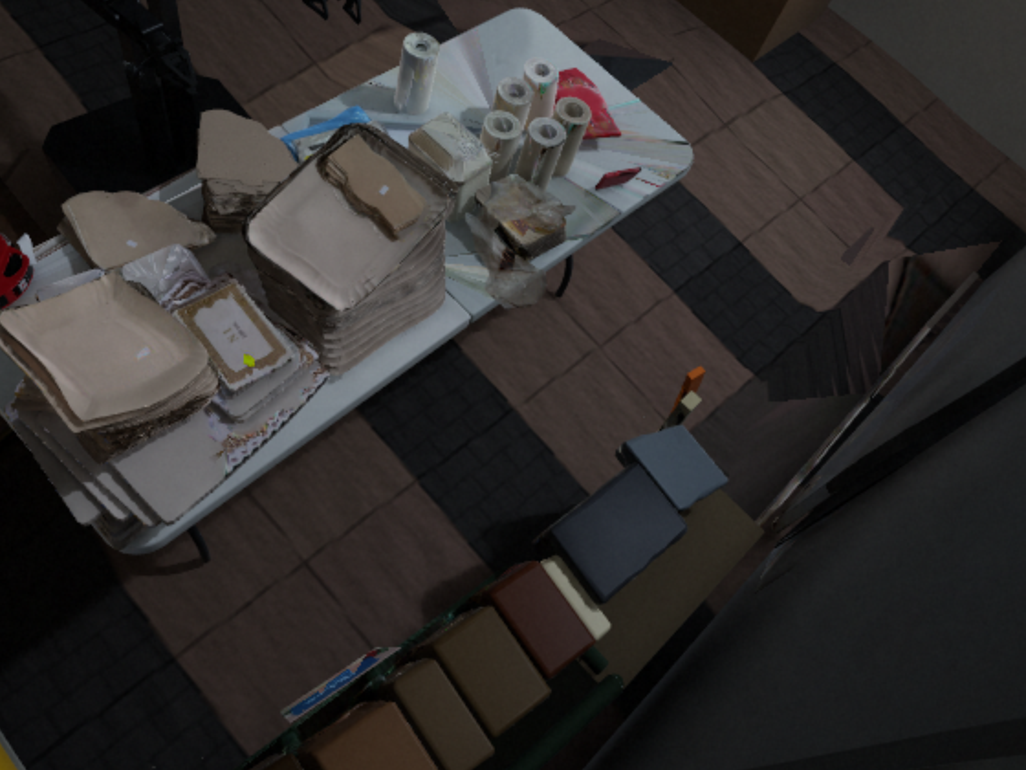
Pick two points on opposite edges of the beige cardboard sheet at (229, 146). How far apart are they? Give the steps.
Physical size ≈ 21.0 cm
Opposite edges: (197, 142), (289, 155)
Apparent size = √((289 − 197)² + (155 − 142)²) = 93 px
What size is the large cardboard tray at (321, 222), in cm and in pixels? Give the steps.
Physical size ≈ 29.1 cm
Opposite edges: (300, 170), (397, 267)
Apparent size = √((397 − 300)² + (267 − 170)²) = 137 px
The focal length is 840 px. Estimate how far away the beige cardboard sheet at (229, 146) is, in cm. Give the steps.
Distance from the camera = focal length × physical size ÷ apparent size = 840 × 21.0 ÷ 93 = 189.7 cm
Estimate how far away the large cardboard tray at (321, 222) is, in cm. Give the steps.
Distance from the camera = focal length × physical size ÷ apparent size = 840 × 29.1 ÷ 137 = 178.4 cm
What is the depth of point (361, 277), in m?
1.687
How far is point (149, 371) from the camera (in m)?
1.400
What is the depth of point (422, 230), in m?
1.716
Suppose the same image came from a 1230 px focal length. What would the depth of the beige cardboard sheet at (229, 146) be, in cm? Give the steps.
Distance from the camera = focal length × physical size ÷ apparent size = 1230 × 21.0 ÷ 93 = 277.7 cm
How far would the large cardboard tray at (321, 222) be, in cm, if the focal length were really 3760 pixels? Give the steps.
Distance from the camera = focal length × physical size ÷ apparent size = 3760 × 29.1 ÷ 137 = 798.7 cm
